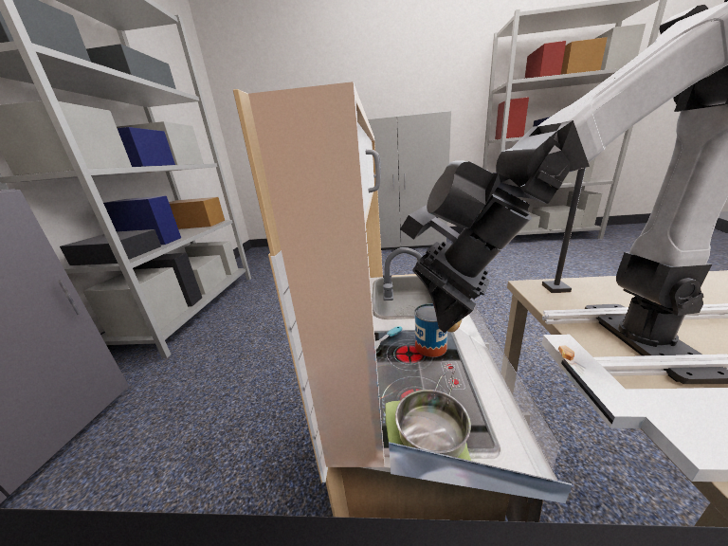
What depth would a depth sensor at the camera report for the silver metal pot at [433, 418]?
Close to 15.9 inches.

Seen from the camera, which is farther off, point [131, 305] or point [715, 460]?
Point [131, 305] is more distant.

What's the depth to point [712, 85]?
The camera is 12.6 inches from point [712, 85].

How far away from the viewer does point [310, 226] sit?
9.2 inches, roughly.

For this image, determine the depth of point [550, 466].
13.3 inches or so.

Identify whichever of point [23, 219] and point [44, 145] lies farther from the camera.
Farther: point [44, 145]

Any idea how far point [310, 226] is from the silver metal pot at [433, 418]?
It's about 13.4 inches.

